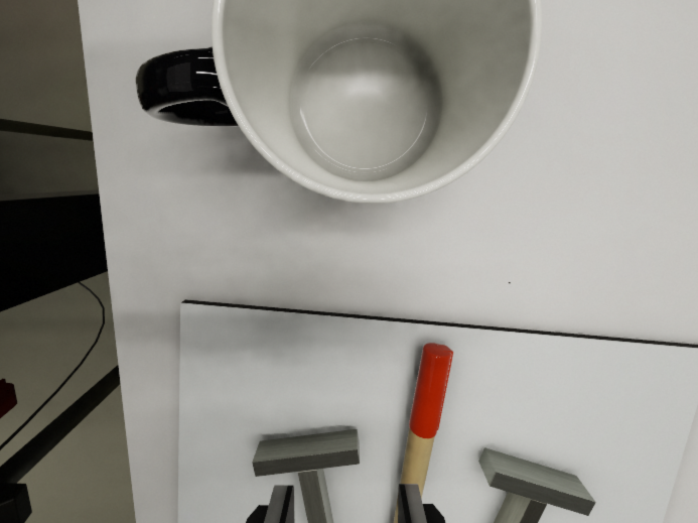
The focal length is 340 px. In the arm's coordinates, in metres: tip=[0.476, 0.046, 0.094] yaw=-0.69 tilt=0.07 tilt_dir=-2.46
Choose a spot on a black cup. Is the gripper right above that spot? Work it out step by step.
Black cup: at (327, 62)
Going straight down, the gripper lands at: (349, 375)
Offset right in the picture ≈ -0.011 m
Offset up in the picture ≈ 0.170 m
Picture right, in the arm's axes = (cos(yaw), sin(yaw)) = (cos(-0.69), sin(-0.69)) = (0.771, -0.637)
Picture up, in the arm's axes = (-sin(yaw), cos(yaw)) = (0.637, 0.771)
Move = offset right × picture right + offset up × picture up = -0.011 × (0.771, -0.637) + 0.170 × (0.637, 0.771) = (0.100, 0.138) m
Target = tip + move = (0.476, 0.046) + (0.100, 0.138) = (0.576, 0.184) m
Length of the move = √(0.100² + 0.138²) = 0.170 m
Lined up (within 0.02 m)? 0.170 ≥ 0.02, so no
